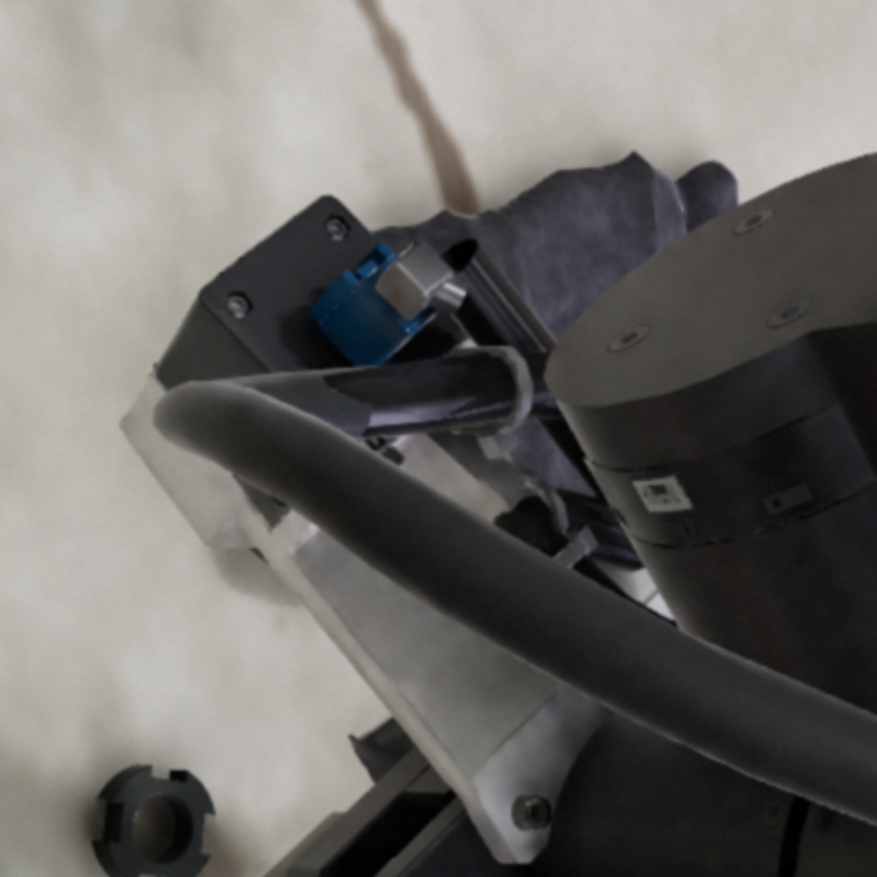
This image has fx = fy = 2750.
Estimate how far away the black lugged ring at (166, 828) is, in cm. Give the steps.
True size ≈ 2.0 cm
Opposite edges: (104, 822), (204, 832)
Size in the image = √((204 − 104)² + (832 − 822)²) = 100 px
Distance from the camera = focal length × true size ÷ size in the image = 2750 × 2.0 ÷ 100 = 55.0 cm
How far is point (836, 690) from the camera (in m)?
0.32
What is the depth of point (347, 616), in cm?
40.0
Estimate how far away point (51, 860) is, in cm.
52.8
